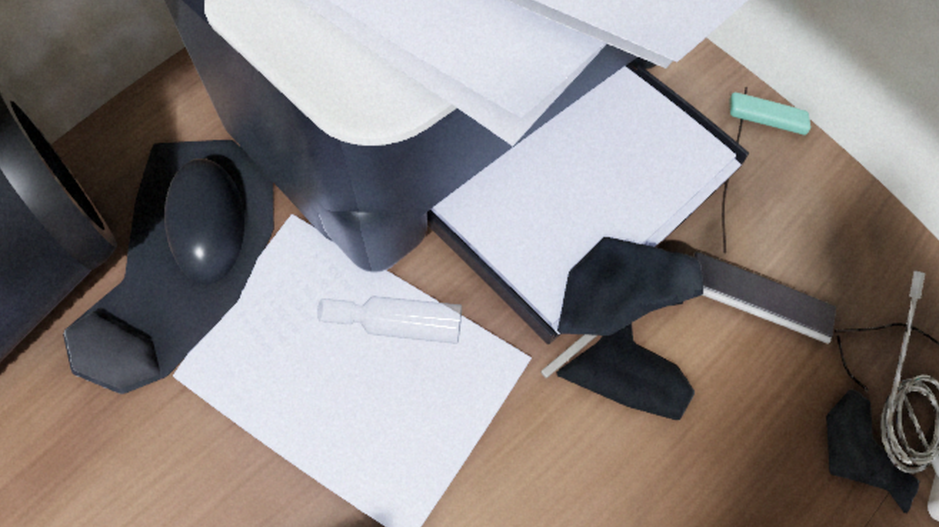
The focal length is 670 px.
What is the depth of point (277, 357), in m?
0.455
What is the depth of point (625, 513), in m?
0.400
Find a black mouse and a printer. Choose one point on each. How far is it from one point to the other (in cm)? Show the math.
Black mouse: pixel (209, 246), depth ~ 46.1 cm
Printer: pixel (422, 70), depth ~ 29.5 cm
Difference in the image plane ~ 16.1 cm
Depth difference = 46.1 - 29.5 = 16.6 cm
Total distance = sqrt(difference in the image plane**2 + depth difference**2) = sqrt(16.1**2 + 16.6**2) = 23.1 cm
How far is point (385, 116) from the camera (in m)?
0.294
